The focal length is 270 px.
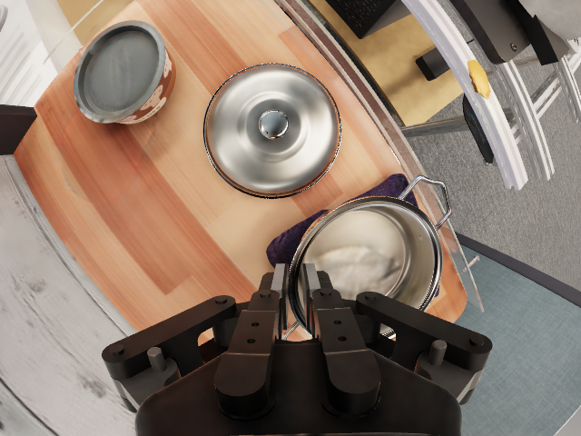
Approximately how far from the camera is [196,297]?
18.5 cm

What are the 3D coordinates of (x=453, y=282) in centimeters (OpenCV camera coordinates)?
(14.4, 5.7, 20.6)

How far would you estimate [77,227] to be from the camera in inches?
6.50

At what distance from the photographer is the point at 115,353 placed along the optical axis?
0.212ft

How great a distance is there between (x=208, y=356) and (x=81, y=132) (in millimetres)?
179

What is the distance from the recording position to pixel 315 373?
65mm

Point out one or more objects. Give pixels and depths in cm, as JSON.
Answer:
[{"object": "silver pot lid", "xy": [272, 140], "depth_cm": 15.6}]

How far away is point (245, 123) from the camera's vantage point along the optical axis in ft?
0.499

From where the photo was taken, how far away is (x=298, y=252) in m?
0.141

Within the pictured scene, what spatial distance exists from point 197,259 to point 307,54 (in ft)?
0.519

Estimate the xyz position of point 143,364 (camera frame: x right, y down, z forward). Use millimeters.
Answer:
(-47, 47, 69)

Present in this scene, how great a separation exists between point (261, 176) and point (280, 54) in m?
0.084

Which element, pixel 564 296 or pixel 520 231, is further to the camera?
pixel 520 231

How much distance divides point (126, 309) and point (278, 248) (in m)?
0.135

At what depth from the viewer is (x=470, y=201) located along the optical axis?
76.5 cm

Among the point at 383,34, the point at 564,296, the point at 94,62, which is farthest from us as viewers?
the point at 383,34

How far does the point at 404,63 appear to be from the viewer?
498mm
